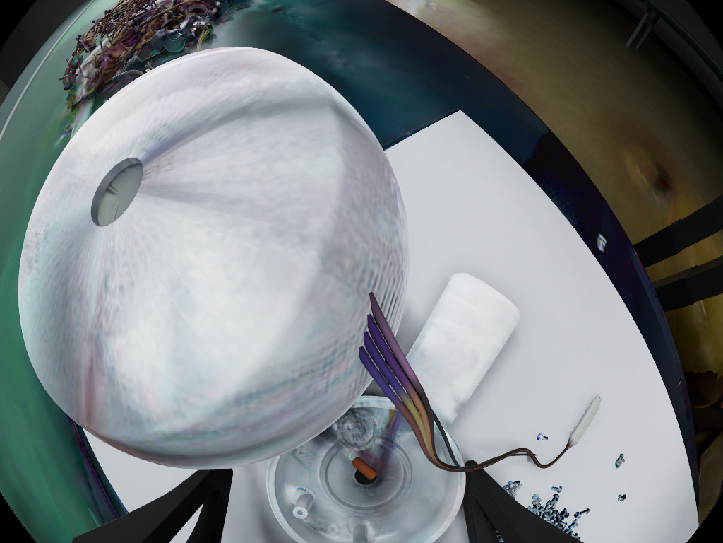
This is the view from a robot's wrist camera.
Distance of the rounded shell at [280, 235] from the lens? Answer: approx. 1.3 in
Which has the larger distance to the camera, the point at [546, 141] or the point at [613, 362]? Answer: the point at [546, 141]
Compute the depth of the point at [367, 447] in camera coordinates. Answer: approx. 4.2 in
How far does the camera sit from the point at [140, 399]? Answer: approx. 1.1 in
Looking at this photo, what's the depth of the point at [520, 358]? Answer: approx. 5.1 in
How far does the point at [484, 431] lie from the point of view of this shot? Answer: approx. 4.7 in
